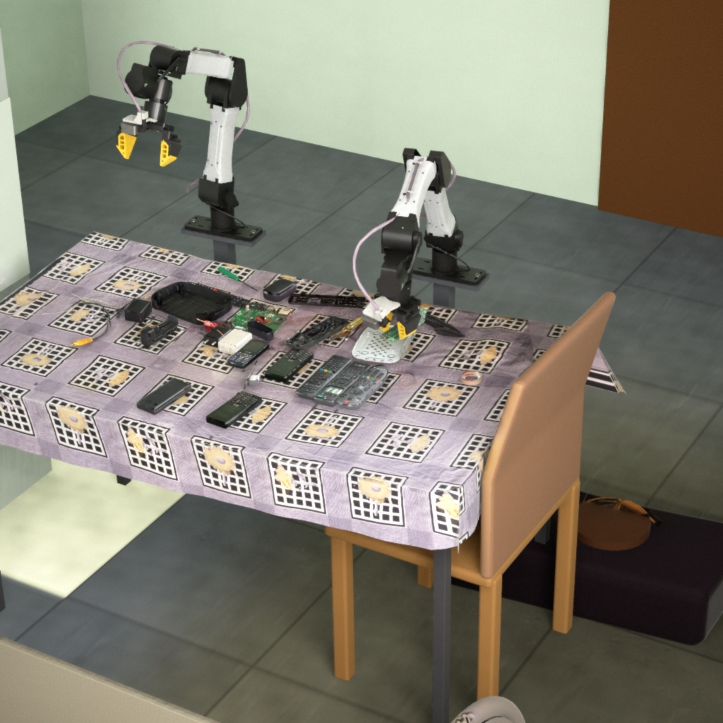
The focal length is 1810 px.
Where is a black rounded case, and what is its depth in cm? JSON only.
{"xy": [278, 289], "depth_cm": 438.9}
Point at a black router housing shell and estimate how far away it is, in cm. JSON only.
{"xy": [185, 308], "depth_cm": 435.7}
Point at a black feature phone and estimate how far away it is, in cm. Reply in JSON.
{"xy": [284, 370], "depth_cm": 406.9}
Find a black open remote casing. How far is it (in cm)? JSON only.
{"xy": [308, 337], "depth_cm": 420.0}
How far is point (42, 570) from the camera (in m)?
4.65
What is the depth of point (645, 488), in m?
4.94
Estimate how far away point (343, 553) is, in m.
4.07
